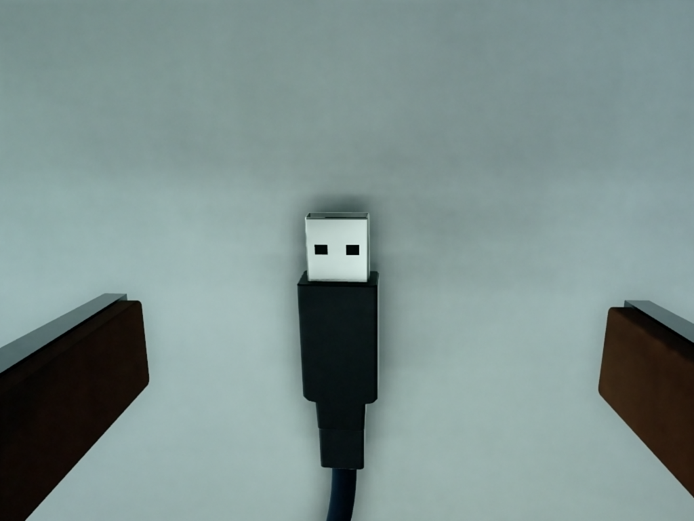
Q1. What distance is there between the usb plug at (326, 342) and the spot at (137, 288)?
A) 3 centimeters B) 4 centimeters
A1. B

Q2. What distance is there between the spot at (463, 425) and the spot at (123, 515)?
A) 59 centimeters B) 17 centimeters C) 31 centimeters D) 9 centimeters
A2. D

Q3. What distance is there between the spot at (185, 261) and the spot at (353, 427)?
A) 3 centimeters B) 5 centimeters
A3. B

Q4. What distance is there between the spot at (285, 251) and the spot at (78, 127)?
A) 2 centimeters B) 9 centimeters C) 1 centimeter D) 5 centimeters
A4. D

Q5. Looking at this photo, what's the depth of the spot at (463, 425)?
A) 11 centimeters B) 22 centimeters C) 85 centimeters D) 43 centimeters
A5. A

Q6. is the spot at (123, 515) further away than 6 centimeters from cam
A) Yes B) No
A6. A

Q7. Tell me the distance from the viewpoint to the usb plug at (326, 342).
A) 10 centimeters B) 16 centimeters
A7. A

